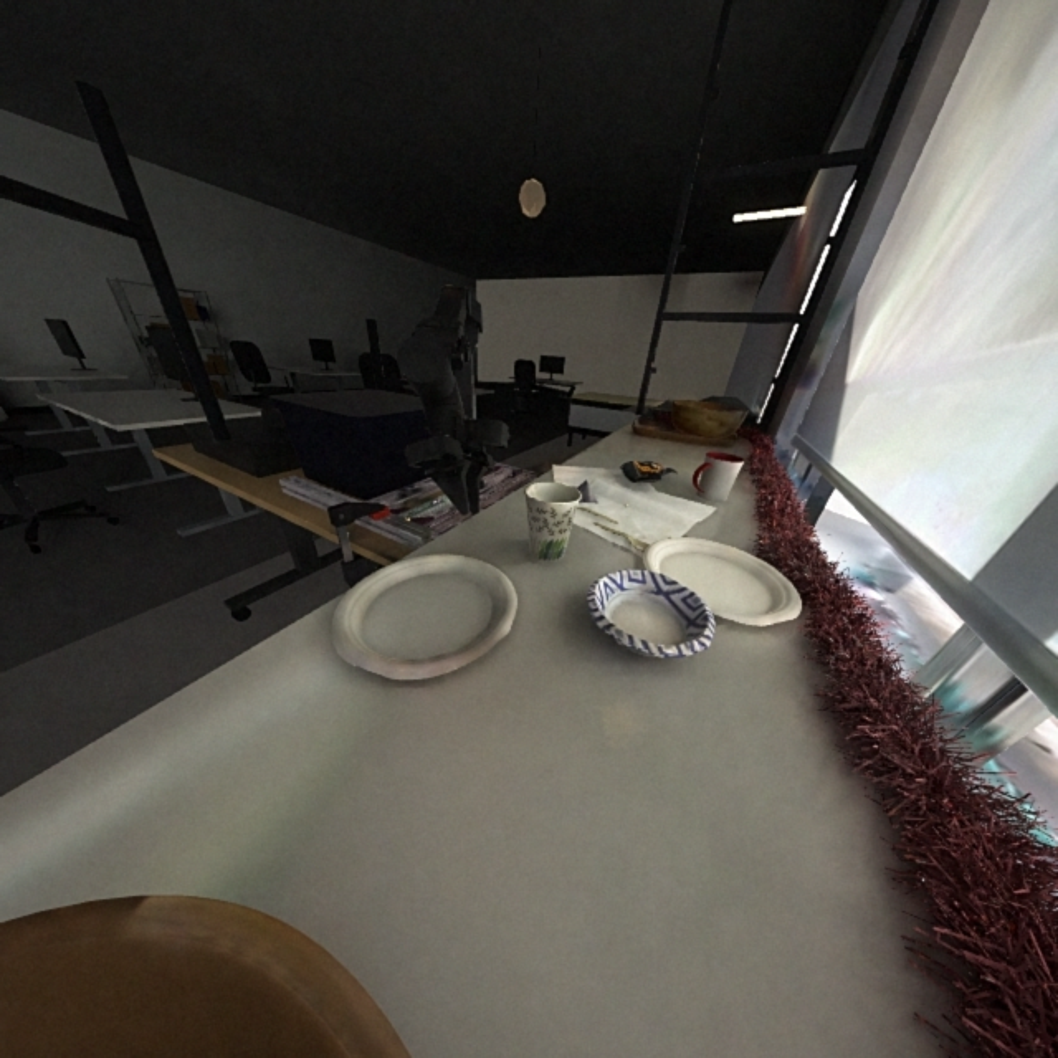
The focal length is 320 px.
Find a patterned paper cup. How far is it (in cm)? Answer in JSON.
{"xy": [551, 508], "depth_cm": 47.9}
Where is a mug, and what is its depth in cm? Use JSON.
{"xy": [718, 475], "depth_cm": 80.0}
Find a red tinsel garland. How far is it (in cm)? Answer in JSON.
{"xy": [999, 923], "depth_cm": 18.0}
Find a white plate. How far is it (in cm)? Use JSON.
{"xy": [404, 571], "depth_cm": 48.0}
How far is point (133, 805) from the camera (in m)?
0.233
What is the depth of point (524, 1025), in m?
0.166
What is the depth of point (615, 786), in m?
0.263
